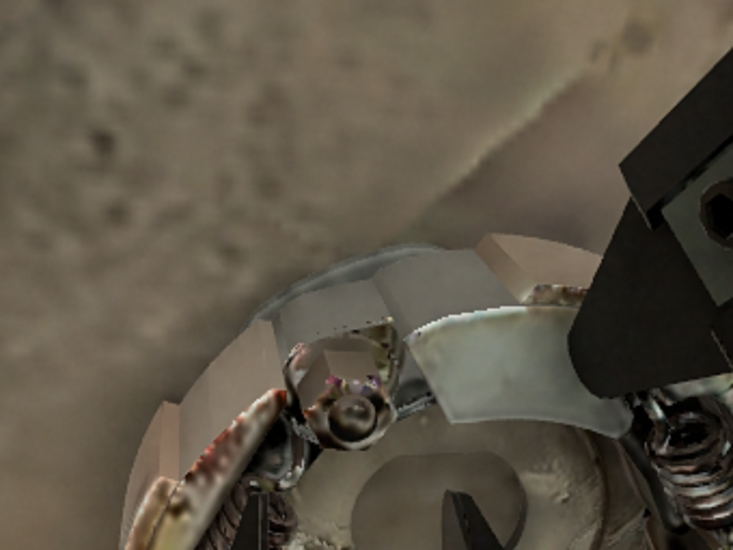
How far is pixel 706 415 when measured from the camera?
12.6 centimetres

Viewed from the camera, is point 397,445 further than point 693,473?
Yes

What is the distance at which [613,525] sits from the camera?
0.15 metres

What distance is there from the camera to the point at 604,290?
0.325ft

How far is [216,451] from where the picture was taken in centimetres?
10.9

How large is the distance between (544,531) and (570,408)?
0.04 meters

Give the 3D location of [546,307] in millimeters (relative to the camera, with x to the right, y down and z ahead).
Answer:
(21, 4, 110)

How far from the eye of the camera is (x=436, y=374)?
0.11 meters

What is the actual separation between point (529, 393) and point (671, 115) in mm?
47

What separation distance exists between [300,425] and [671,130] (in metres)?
0.06

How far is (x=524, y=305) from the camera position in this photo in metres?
0.11

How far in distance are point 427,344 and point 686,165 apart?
4.2cm

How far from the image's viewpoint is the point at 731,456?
0.407 ft

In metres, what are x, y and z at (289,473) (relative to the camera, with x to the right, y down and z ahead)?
(-0.010, 0.025, 0.115)

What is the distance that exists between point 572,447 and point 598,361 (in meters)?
0.05

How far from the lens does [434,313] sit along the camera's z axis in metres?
0.11

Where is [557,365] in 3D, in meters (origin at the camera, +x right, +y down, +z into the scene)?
(0.022, 0.011, 0.113)

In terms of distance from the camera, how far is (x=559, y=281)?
0.367 ft

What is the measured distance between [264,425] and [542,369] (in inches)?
1.33
